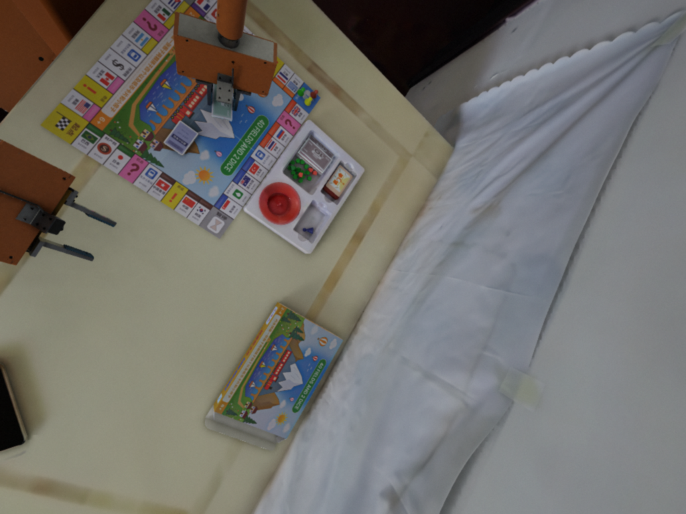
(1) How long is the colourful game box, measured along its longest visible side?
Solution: 33.6 cm
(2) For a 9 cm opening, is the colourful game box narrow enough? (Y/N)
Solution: N
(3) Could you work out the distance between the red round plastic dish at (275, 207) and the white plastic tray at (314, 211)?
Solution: 10.7 cm
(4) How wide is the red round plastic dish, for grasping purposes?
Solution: 10.2 cm
